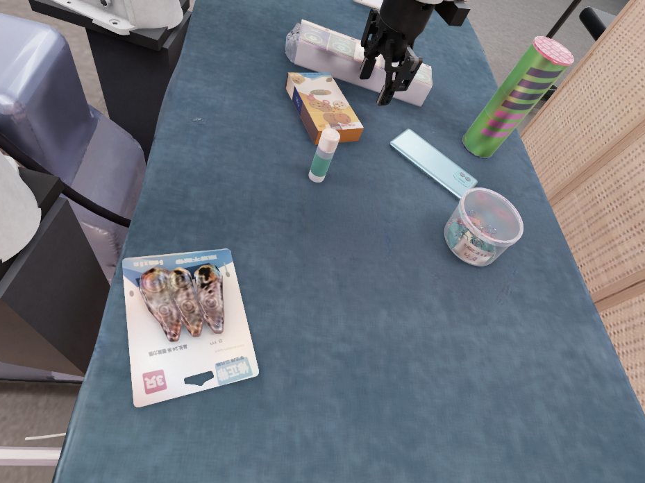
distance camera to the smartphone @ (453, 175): 66.2 cm.
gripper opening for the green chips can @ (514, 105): 6.7 cm.
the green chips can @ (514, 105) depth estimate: 62.8 cm.
